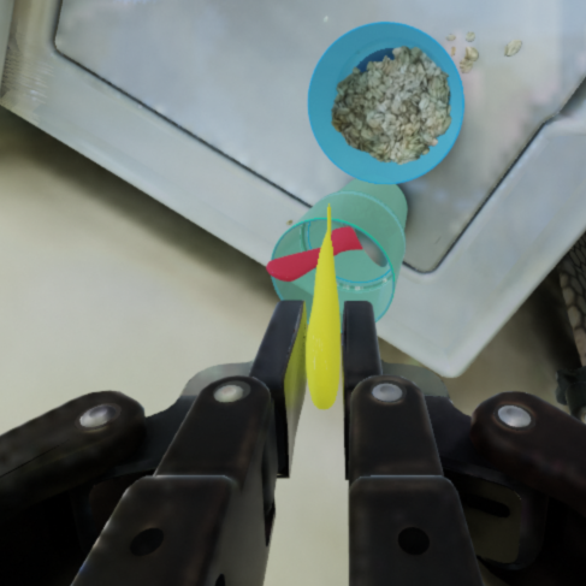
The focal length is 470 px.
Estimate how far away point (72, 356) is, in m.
0.376
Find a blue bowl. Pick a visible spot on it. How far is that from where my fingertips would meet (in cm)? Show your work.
Where the fingertips would meet: at (325, 336), depth ≈ 12.1 cm
Blue bowl: at (354, 49), depth ≈ 37.7 cm
Forward = object depth - fingertip depth = 37.7 - 12.1 = 25.6 cm
Right of the fingertips ≈ 1.0 cm
Down from the fingertips ≈ -17.3 cm
Straight-line distance = √(forward² + right² + down²) = √(25.6² + 1.0² + (-17.3)²) = 30.9 cm
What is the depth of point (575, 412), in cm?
33.7
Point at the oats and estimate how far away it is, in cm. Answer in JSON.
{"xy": [416, 141], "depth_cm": 38.5}
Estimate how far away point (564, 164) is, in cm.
38.7
